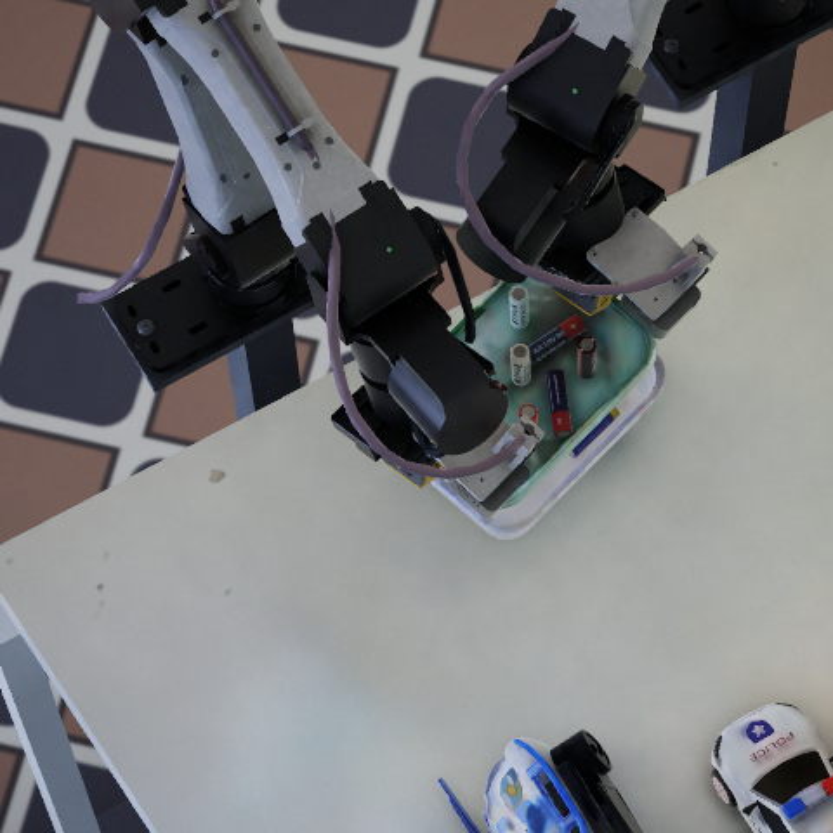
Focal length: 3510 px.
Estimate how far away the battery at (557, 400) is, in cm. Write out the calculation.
Actual size ≈ 5.0 cm
Edges: (553, 369), (563, 437)
Size in pixels = √((563 − 553)² + (437 − 369)²) = 69 px
Depth = focal length × actual size ÷ size in pixels = 3510 × 5.0 ÷ 69 = 254.3 cm
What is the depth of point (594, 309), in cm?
250.0
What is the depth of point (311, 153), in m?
2.25
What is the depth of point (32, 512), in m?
3.36
